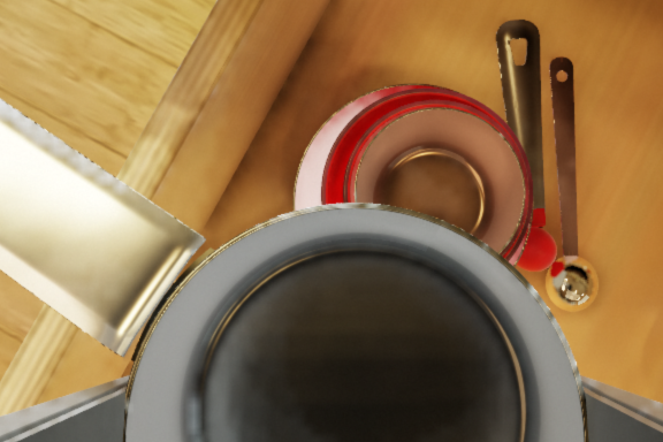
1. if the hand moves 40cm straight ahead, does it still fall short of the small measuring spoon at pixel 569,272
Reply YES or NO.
NO
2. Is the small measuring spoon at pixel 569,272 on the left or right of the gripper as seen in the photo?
right
